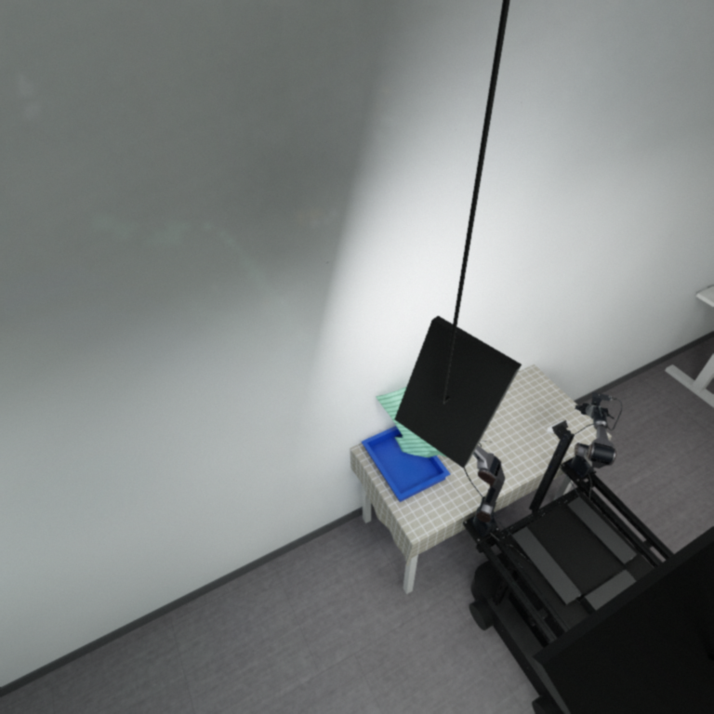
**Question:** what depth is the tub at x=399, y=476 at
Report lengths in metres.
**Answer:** 2.47 m

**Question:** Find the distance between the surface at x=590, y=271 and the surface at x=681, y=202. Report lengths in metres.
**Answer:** 0.59 m

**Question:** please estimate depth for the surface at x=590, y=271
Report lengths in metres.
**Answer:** 2.63 m

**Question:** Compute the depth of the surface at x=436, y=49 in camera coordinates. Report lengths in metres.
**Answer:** 1.46 m

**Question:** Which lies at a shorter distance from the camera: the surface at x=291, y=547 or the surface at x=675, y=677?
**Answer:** the surface at x=675, y=677

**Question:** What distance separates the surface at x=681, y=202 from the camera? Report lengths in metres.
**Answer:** 2.63 m

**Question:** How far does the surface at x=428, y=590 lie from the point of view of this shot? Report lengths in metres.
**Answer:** 2.82 m

